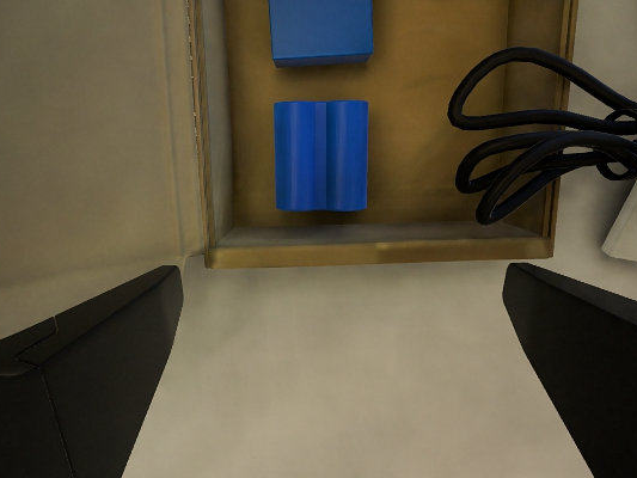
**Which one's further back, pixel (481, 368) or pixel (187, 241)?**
Pixel (481, 368).

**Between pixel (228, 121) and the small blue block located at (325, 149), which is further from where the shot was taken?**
Pixel (228, 121).

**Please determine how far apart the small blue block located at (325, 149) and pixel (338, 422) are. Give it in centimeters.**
About 13.8 cm.

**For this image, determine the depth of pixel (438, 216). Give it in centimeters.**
About 20.0 cm.

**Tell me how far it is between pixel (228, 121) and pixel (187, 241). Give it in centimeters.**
About 6.0 cm.

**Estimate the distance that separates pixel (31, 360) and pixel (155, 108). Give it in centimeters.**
About 9.8 cm.

